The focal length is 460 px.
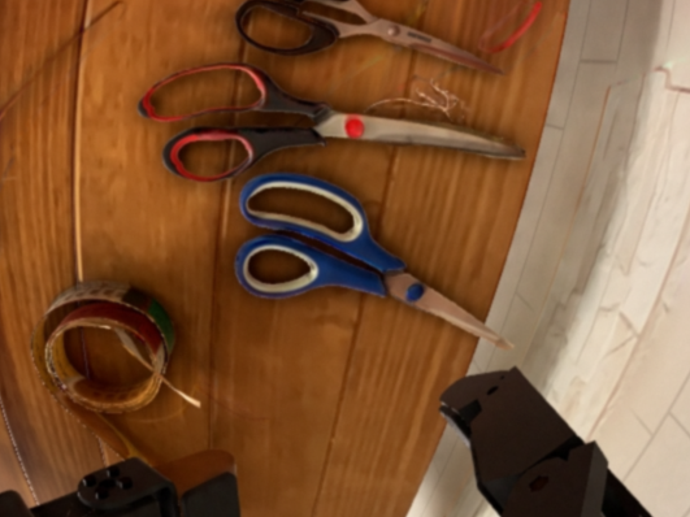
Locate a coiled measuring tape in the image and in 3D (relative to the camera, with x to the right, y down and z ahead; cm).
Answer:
(65, 389), at (-18.9, 8.4, 25.9)

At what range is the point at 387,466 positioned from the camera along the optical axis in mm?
343

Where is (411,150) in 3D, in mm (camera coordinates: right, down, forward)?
(37, -61, 250)

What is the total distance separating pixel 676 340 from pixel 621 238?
0.303 feet

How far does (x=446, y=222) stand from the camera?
26.9 centimetres

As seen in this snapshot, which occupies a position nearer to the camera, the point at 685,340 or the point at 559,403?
the point at 685,340

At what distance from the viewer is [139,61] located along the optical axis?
0.700 ft

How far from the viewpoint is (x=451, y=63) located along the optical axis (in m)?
0.23

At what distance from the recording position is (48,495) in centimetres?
32.4

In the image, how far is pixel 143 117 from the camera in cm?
22.5

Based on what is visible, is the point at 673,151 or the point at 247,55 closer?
the point at 247,55

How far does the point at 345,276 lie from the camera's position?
26.1 cm

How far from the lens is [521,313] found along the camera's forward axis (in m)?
0.42

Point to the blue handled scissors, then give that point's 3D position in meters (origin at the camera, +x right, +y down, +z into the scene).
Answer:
[442,307], at (0.061, 0.030, 0.281)

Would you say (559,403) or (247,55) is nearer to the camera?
(247,55)

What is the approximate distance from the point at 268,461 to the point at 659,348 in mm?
296

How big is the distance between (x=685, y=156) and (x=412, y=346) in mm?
227

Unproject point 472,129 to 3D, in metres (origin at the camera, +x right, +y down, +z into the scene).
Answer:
(0.071, -0.073, 0.243)

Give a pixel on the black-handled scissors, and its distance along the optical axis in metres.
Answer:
(430, 44), 0.223 metres

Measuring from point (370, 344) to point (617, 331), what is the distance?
7.09 inches
